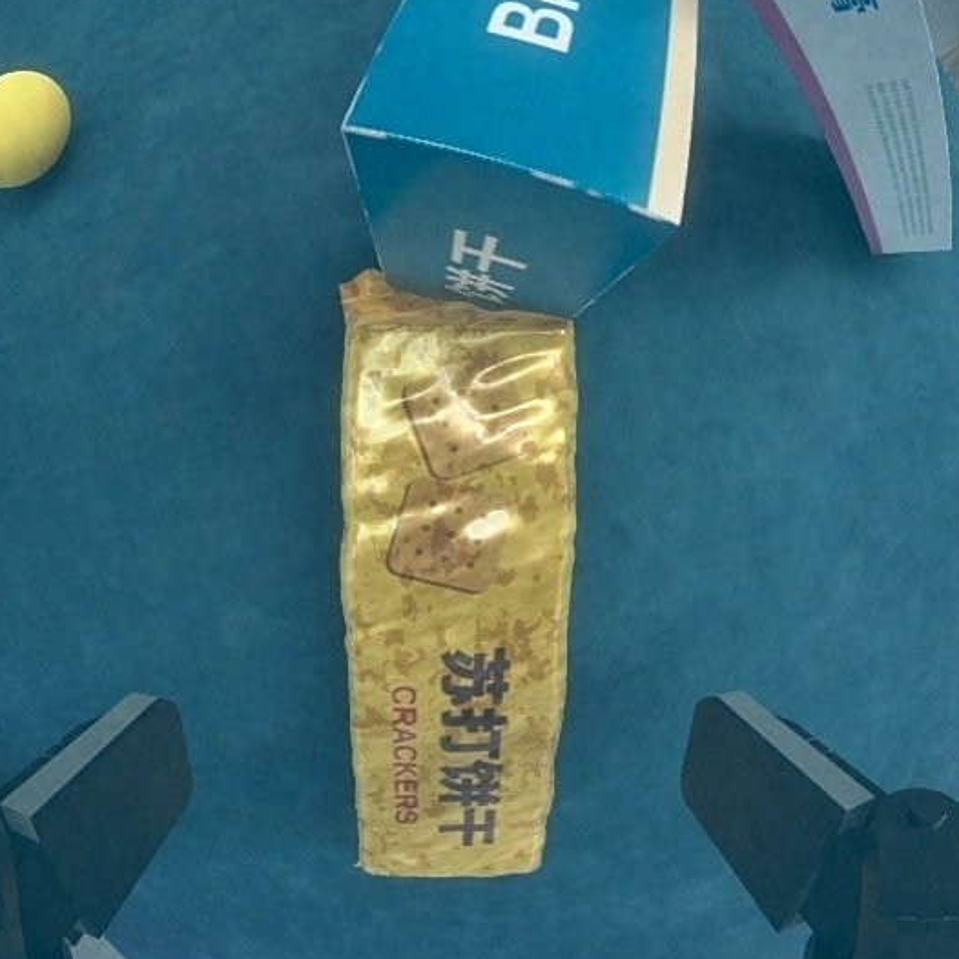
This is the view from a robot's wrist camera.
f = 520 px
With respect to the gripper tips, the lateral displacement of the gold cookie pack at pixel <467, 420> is 0.7 cm right.
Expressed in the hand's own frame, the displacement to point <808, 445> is 13.6 cm right, 5.0 cm up and 7.7 cm forward.
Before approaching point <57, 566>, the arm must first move 14.0 cm left and 0.5 cm up.
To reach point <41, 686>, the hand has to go left.
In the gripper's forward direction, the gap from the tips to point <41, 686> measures 7.8 cm.
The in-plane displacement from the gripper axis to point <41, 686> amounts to 16.2 cm left and 5.0 cm down.
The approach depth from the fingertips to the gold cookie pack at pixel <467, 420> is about 4.1 cm.
